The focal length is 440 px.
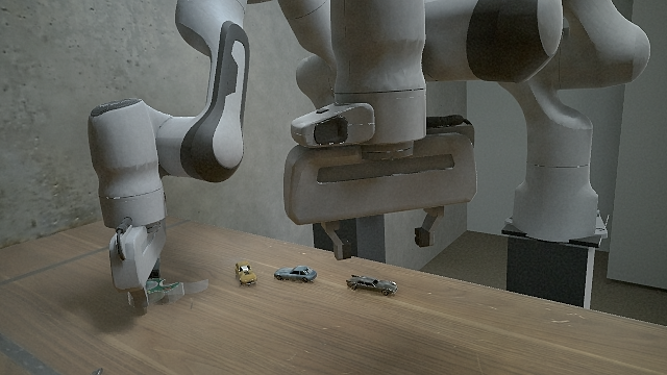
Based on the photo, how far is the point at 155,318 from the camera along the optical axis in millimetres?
640

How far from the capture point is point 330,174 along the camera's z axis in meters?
0.42

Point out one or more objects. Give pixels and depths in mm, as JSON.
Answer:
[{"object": "dark silver toy car", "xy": [371, 284], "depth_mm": 674}, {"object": "blue toy car", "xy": [310, 273], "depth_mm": 727}, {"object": "yellow toy car", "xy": [249, 276], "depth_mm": 731}]

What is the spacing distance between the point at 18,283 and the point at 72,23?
0.63 meters

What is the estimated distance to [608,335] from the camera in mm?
534

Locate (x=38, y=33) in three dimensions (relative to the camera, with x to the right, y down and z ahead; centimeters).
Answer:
(-67.4, -35.1, 100.4)

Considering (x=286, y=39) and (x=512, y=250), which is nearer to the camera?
(x=512, y=250)

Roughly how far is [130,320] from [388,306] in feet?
1.22

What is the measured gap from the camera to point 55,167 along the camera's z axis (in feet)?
3.46

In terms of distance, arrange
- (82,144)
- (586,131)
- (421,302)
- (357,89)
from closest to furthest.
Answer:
(357,89)
(421,302)
(586,131)
(82,144)

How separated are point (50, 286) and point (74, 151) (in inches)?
17.25

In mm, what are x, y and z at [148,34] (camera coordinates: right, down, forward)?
(-511, -422, 1216)

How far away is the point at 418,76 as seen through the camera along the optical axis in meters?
0.40

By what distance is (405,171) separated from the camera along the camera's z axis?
437mm

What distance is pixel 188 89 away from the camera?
4.365ft

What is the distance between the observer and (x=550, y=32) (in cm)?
37.7

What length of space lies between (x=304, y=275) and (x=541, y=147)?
497 millimetres

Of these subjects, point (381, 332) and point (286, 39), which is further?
point (286, 39)
